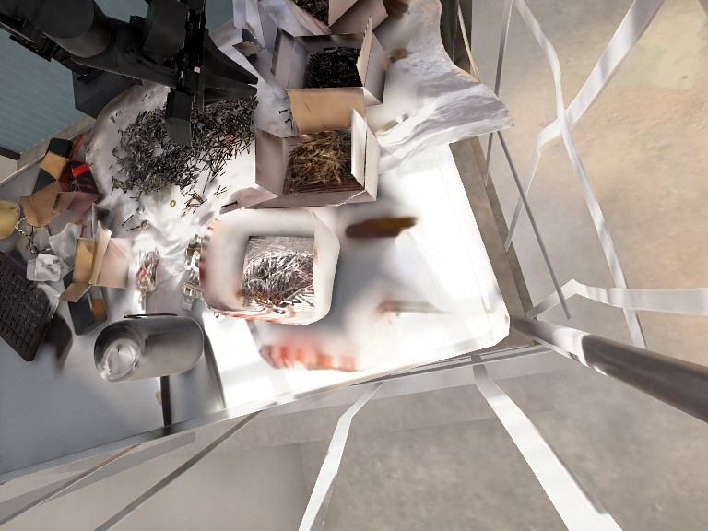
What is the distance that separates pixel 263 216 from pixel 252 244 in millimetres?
74

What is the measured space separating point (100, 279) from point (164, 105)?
1.079 ft

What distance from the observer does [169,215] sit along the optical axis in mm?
596

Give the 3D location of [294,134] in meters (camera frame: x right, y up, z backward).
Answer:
(-0.090, 0.200, -0.529)

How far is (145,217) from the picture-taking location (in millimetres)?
617

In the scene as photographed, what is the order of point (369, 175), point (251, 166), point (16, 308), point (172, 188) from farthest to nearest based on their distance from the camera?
point (16, 308) > point (172, 188) > point (251, 166) > point (369, 175)

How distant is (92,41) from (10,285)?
0.628 m

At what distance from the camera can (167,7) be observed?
14.17 inches

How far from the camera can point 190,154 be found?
1.933 feet

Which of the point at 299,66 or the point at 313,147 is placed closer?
the point at 313,147

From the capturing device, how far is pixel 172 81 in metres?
0.426

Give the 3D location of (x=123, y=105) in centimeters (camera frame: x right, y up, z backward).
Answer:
(-45.5, 31.5, -68.6)

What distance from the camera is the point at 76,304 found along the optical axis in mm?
619

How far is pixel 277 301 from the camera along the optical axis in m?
0.489

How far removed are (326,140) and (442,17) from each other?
901mm

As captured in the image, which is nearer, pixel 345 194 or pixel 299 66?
pixel 345 194

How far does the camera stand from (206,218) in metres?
0.565
